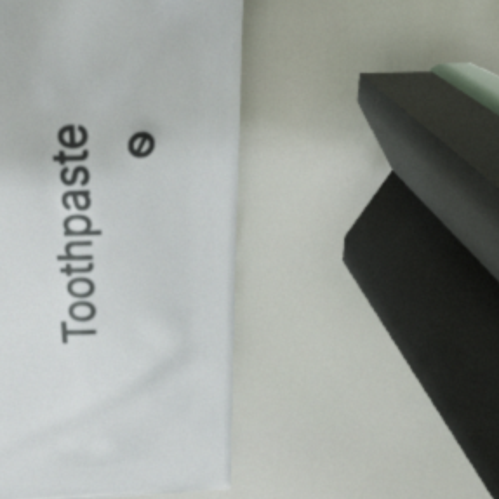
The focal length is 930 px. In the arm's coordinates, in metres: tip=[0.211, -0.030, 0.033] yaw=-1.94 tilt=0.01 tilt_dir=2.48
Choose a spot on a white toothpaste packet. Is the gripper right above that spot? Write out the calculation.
White toothpaste packet: pixel (35, 169)
Where the gripper would land: (89, 126)
Gap right in the image ~ -0.006 m
Gap up in the image ~ -0.006 m
Image right, in the arm's axes = (cos(yaw), sin(yaw)) = (cos(-1.94), sin(-1.94)) = (-0.361, -0.933)
Image up, in the arm's axes = (-sin(yaw), cos(yaw)) = (0.933, -0.361)
Move = gap right * image right + gap up * image up = -0.006 * (-0.361, -0.933) + (-0.006) * (0.933, -0.361) = (-0.003, 0.008) m
New position = tip + move = (0.211, -0.030) + (-0.003, 0.008) = (0.208, -0.022) m
Distance to move = sqrt((-0.003)**2 + 0.008**2) = 0.009 m
Lined up (within 0.02 m)? 0.009 < 0.02, so yes
